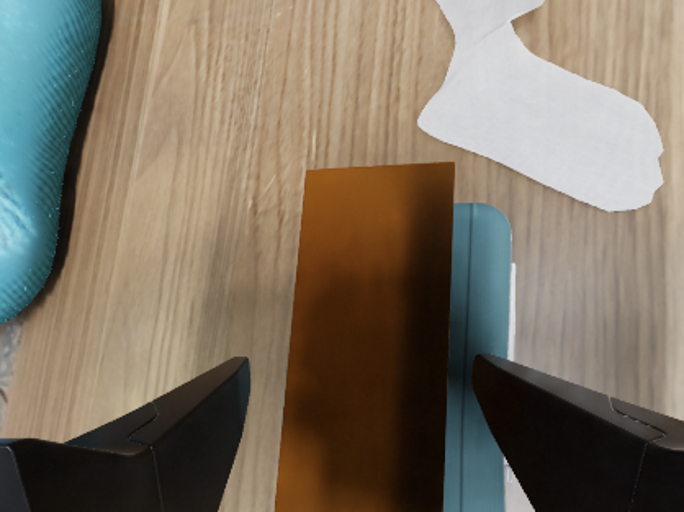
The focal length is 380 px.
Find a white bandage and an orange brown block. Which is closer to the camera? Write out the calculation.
White bandage: at (614, 149), depth ≈ 15.7 cm
Orange brown block: at (388, 457), depth ≈ 8.9 cm
Comparison: 8.9 < 15.7
Answer: orange brown block
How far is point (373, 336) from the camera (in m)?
0.09
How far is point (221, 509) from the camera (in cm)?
18.5
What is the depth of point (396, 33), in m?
0.20
